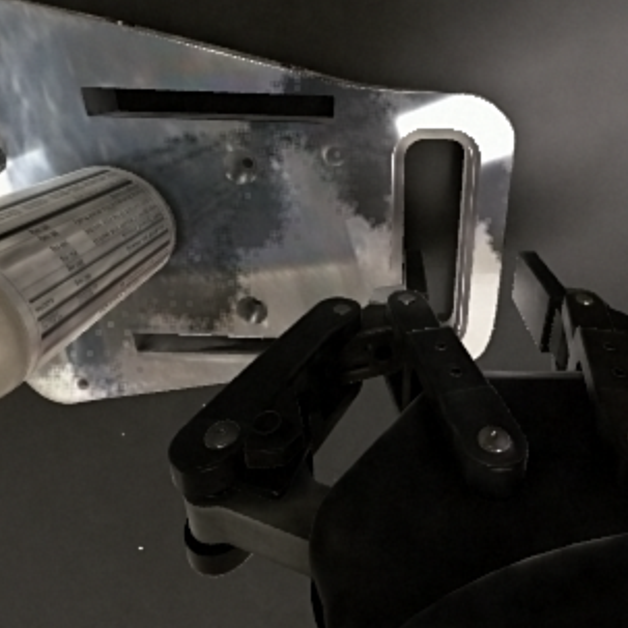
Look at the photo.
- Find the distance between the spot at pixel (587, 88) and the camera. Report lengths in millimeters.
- 141 mm
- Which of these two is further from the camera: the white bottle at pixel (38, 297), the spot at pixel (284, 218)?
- the spot at pixel (284, 218)
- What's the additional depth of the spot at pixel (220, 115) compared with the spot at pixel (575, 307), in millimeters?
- 72 mm
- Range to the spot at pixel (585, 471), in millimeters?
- 72 mm
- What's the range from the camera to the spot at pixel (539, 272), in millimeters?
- 134 mm
